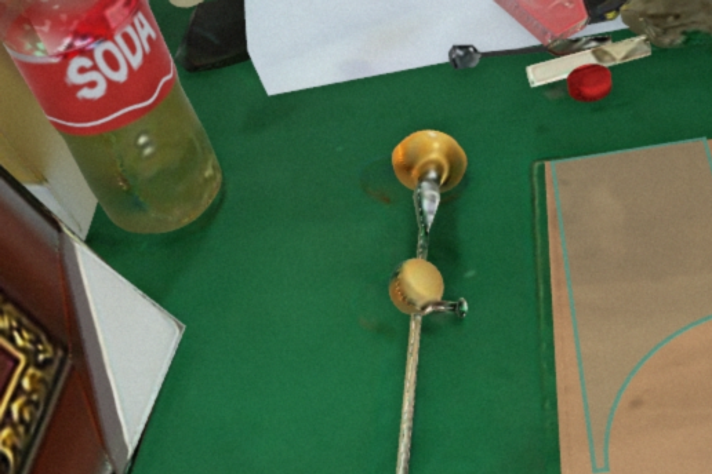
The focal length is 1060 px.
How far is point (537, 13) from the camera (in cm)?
78.1
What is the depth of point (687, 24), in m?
0.744
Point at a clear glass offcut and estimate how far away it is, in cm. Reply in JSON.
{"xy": [661, 243], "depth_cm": 62.0}
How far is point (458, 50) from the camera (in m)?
0.768
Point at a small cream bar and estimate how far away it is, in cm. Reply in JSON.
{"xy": [623, 51], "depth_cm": 73.9}
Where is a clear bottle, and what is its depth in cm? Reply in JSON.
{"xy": [122, 64], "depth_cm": 61.1}
